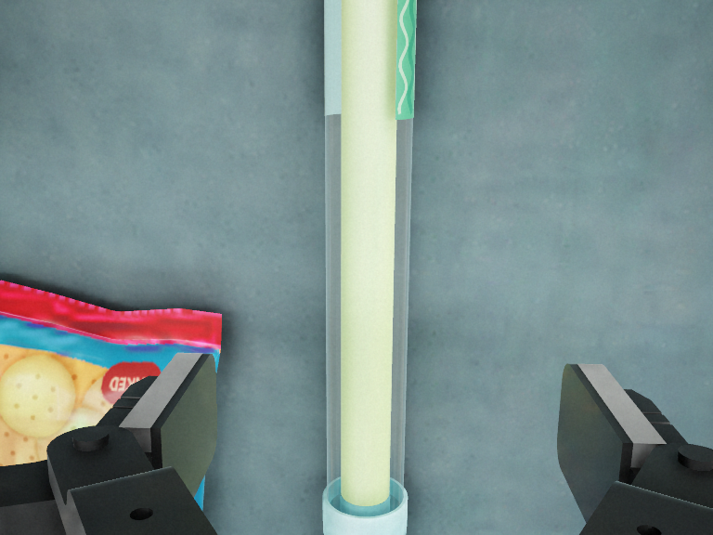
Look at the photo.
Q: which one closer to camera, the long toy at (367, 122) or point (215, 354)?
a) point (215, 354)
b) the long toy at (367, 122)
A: b)
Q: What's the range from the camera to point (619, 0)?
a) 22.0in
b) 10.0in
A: b)
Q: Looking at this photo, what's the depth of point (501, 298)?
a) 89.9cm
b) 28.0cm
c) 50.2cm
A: b)
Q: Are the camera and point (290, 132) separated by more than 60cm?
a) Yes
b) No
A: b)
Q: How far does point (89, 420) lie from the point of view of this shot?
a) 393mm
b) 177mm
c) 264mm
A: c)
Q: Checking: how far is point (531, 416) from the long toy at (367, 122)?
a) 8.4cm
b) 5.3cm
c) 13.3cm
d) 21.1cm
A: c)
